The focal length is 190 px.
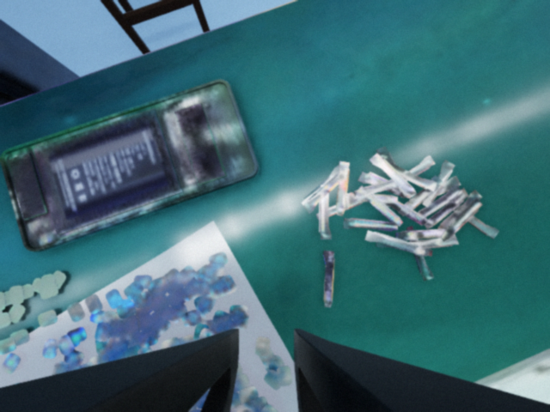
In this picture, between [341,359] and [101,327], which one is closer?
[341,359]

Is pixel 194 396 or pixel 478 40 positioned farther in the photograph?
pixel 478 40

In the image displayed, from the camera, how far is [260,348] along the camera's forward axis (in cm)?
12.2

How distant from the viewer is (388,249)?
13.1 centimetres

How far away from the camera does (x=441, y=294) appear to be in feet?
0.426

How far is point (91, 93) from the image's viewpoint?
0.447 ft

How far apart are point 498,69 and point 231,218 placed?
8.90 inches

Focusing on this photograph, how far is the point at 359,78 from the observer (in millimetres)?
139

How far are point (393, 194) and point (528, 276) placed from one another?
0.109 metres

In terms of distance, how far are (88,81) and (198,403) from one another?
23.4 cm

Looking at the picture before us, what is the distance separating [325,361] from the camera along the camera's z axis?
0.037 metres

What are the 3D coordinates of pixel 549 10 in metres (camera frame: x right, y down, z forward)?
(0.209, -0.149, 0.143)

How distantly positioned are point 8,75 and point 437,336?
1.843ft

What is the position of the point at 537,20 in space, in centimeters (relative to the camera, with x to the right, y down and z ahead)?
(19.9, -14.1, 14.3)

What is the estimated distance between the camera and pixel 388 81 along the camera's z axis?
13.9 centimetres

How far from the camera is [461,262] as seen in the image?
13.1cm
